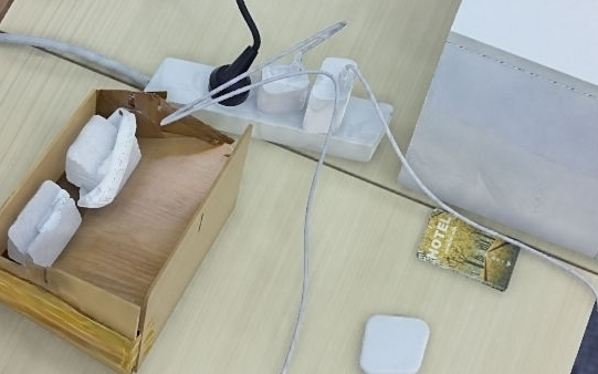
From the camera, how far is the white cable near column 329, row 32?
A: 1.7 m B: 3.6 m
A

Checking: how far is the surface at column 137, row 250 from my camera right now?
A: 1.6 m B: 0.7 m C: 0.3 m
A

Give the depth of the surface at column 170, row 62 relative to the camera.
A: 6.2 m B: 11.7 m C: 3.2 m D: 1.7 m
D

